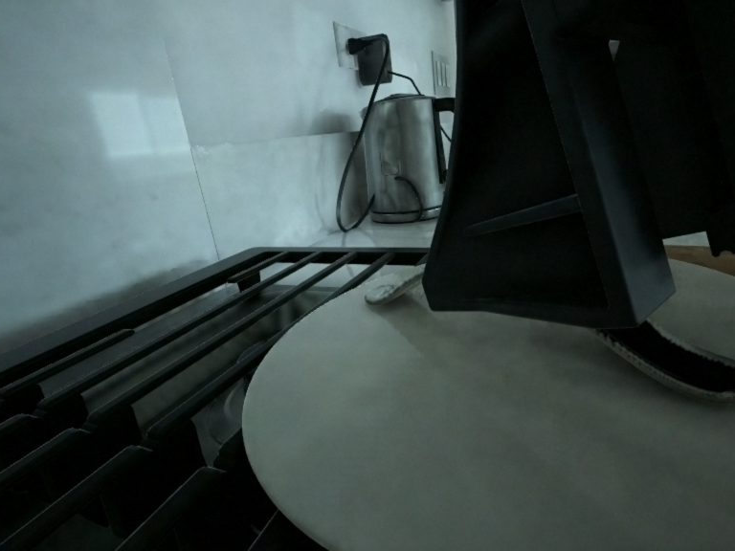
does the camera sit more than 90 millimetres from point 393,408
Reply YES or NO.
YES.
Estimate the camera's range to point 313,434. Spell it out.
One hundred twenty-eight millimetres.
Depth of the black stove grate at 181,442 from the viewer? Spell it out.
One hundred sixty-three millimetres.
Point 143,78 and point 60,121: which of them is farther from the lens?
Point 143,78.
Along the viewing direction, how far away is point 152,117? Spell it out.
Three hundred eighty-six millimetres.
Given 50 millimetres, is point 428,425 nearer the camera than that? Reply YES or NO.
NO.
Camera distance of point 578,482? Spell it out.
Ninety-one millimetres.
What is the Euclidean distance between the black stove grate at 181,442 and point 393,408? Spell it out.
Eighty-nine millimetres.
